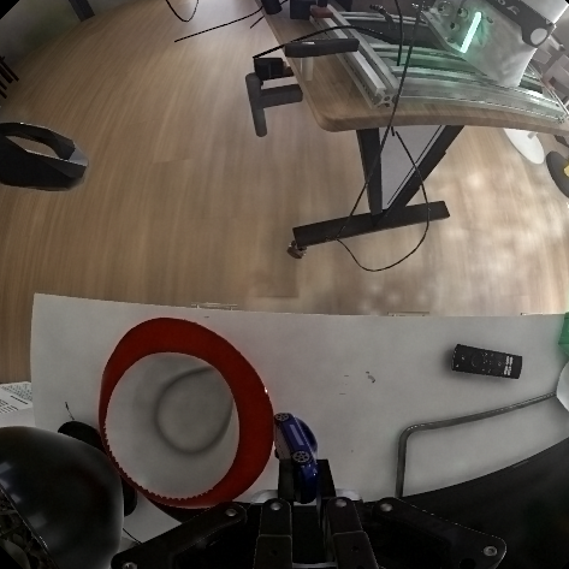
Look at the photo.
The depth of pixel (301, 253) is ninety-four centimetres.
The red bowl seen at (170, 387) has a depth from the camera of thirty-three centimetres.
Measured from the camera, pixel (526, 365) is thirty-two centimetres away.
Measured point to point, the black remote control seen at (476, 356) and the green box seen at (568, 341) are twenty-five centimetres apart.
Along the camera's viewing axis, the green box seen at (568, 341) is twenty-nine centimetres out.
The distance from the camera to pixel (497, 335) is thirty-three centimetres.
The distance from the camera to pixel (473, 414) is thirty-one centimetres.
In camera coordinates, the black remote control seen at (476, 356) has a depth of thirty-one centimetres.
